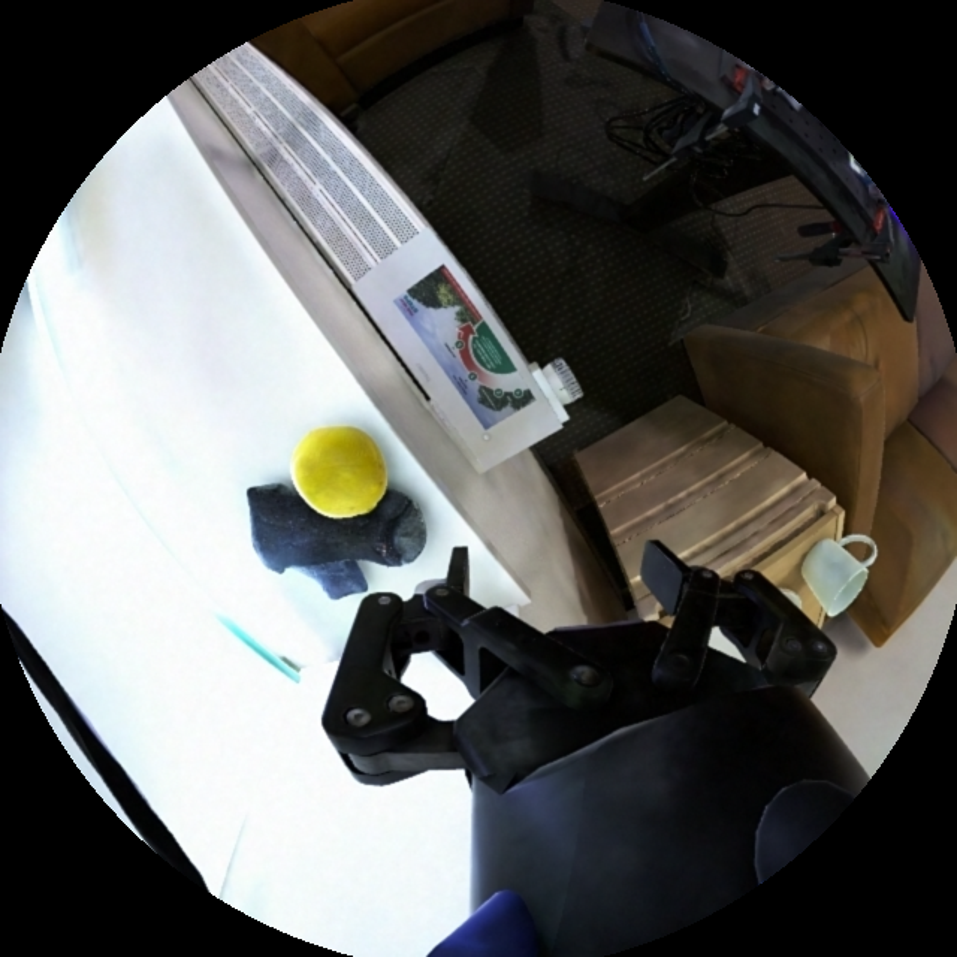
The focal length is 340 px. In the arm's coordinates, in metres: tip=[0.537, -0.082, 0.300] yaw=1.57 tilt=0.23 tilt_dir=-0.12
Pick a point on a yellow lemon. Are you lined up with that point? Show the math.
Yellow lemon: at (328, 483)
Where the gripper would land: (520, 406)
Offset right in the picture ~ -0.143 m
Offset up in the picture ~ 0.011 m (measured in the arm's xy plane; from this camera angle, the point appears below the landing spot)
Picture right, in the arm's axes = (cos(yaw), sin(yaw)) = (cos(1.57), sin(1.57)) = (0.001, 1.000)
Picture up, in the arm's axes = (-sin(yaw), cos(yaw)) = (-1.000, 0.001)
Move = offset right * picture right + offset up * picture up = -0.143 * (0.001, 1.000) + 0.011 * (-1.000, 0.001) = (-0.011, -0.143) m
Target = tip + move = (0.537, -0.082) + (-0.011, -0.143) = (0.526, -0.225) m
Length of the move = sqrt((-0.011)**2 + (-0.143)**2) = 0.143 m
Lined up (within 0.02 m)? 0.143 >= 0.02, so no
